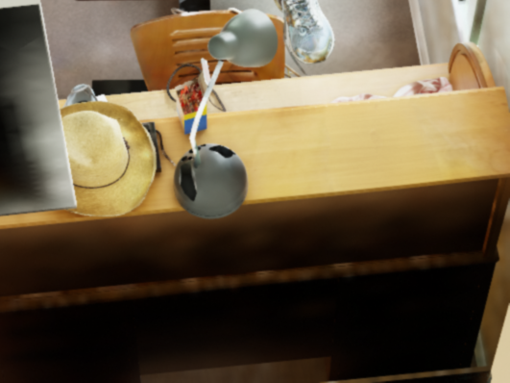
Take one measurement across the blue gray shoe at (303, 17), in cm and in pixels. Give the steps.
Actual span: about 9.5 cm
Opposite edges: (283, 27), (320, 10)
Span in the image = sqrt((320 - 283)^2 + (27 - 10)^2) = 41 px
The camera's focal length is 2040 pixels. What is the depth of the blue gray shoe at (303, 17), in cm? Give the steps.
Depth = focal length * actual span / span in the image = 2040 * 9.5 / 41 = 472.7 cm
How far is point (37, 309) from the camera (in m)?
4.872
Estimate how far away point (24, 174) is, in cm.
418.4
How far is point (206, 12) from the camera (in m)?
5.137
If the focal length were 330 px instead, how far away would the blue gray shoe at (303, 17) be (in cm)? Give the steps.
Depth = focal length * actual span / span in the image = 330 * 9.5 / 41 = 76.5 cm
